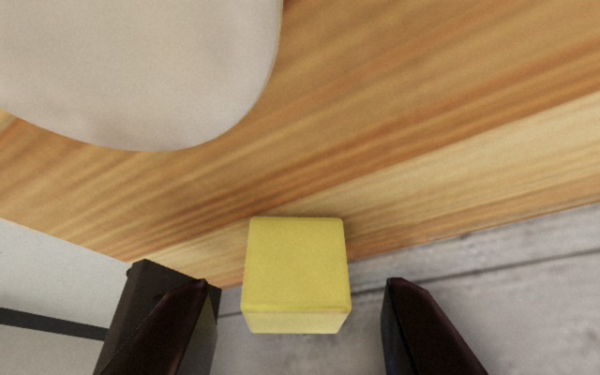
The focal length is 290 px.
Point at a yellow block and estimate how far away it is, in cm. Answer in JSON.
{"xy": [277, 277], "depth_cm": 8.2}
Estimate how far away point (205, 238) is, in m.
0.109
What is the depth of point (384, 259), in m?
0.117
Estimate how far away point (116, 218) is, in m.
0.097
